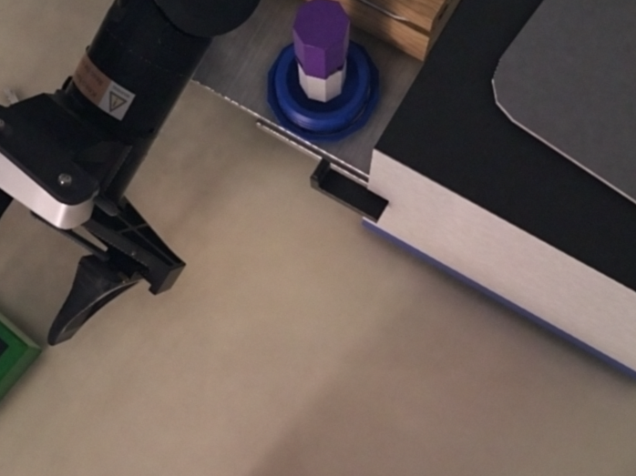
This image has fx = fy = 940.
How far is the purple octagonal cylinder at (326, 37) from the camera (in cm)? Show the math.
Real size ≈ 3.0 cm
Edges: (293, 36), (348, 39)
Size in the image = sqrt((348 - 293)^2 + (39 - 36)^2) = 55 px
Distance from the camera = focal length * real size / size in the image = 940 * 3.0 / 55 = 51.3 cm
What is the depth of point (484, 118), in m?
0.446
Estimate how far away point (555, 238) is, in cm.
43.5
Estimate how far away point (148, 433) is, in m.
0.611
